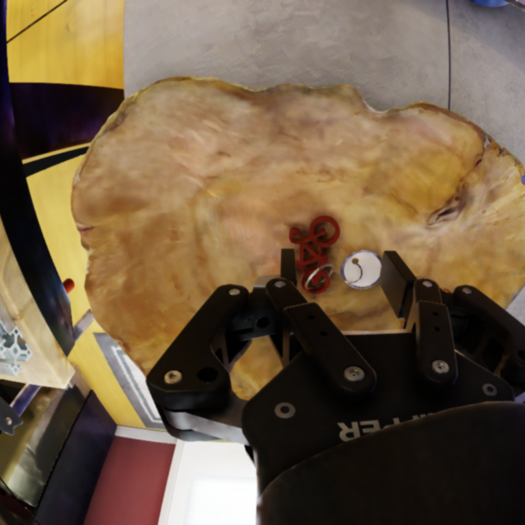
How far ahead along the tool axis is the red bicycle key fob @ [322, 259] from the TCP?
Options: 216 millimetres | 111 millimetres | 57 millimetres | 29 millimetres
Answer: 29 millimetres
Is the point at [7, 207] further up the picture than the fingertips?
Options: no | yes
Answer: yes
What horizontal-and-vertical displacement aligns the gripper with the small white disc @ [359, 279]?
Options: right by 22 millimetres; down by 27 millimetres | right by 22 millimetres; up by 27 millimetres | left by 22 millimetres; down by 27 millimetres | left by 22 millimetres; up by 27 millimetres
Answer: right by 22 millimetres; down by 27 millimetres
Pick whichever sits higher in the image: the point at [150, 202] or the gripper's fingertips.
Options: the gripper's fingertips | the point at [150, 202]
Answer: the point at [150, 202]
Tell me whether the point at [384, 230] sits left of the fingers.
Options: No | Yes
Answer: No
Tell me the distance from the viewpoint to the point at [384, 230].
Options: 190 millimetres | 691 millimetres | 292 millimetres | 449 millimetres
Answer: 190 millimetres
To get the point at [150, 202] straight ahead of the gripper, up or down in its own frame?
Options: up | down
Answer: up
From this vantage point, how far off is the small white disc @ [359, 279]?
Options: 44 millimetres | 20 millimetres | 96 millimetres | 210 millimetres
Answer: 210 millimetres
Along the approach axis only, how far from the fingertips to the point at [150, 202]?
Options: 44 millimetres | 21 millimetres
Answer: 21 millimetres
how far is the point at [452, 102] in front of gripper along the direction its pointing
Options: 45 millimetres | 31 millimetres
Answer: 45 millimetres
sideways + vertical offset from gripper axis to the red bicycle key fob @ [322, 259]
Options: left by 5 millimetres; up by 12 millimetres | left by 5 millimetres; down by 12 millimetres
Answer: left by 5 millimetres; down by 12 millimetres
